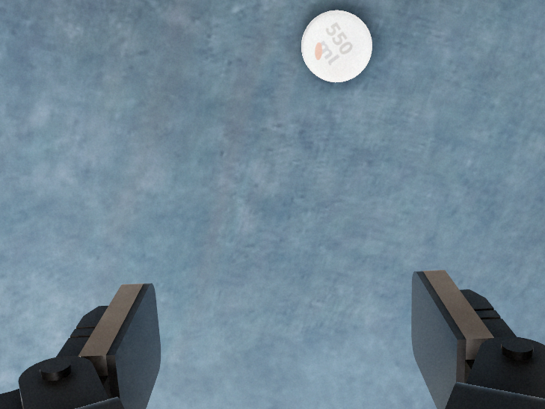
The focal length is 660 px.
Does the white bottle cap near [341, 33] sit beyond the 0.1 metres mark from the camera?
yes
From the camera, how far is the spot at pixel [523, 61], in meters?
Looks like 0.31 metres.
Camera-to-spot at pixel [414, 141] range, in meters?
That's 0.32 metres.
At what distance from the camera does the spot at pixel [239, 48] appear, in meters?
Roughly 0.31 metres.
